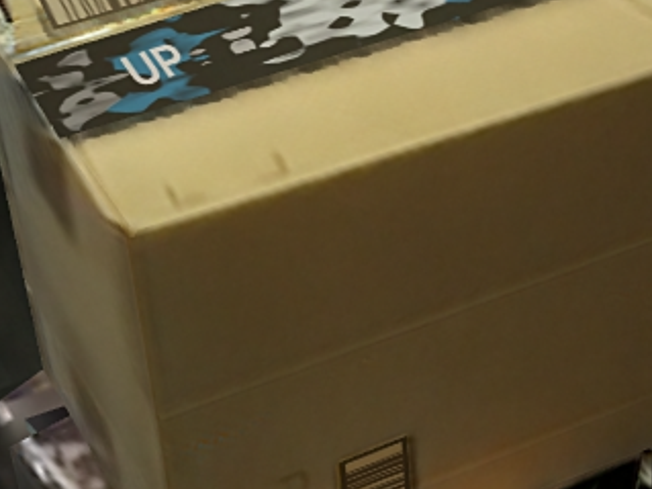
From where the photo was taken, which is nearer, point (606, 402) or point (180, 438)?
point (180, 438)

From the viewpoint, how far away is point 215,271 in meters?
0.85

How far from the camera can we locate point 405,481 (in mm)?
983

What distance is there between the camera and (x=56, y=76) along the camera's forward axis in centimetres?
90.0

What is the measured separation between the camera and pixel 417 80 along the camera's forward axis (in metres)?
0.90

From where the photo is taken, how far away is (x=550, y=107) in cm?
88.7

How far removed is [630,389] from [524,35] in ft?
0.68

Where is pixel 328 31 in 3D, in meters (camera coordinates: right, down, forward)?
(0.001, -0.099, 0.922)

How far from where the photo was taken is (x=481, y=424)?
0.99 metres

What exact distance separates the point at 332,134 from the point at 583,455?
0.27 meters

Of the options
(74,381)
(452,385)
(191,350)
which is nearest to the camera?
(191,350)

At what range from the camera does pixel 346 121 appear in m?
0.88

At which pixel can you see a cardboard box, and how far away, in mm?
(430, 322), 929 mm

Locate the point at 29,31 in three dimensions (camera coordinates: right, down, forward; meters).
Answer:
(-0.143, -0.102, 0.944)

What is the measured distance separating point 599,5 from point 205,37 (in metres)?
0.19

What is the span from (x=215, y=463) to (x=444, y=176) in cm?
17.2

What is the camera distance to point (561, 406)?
1006 millimetres
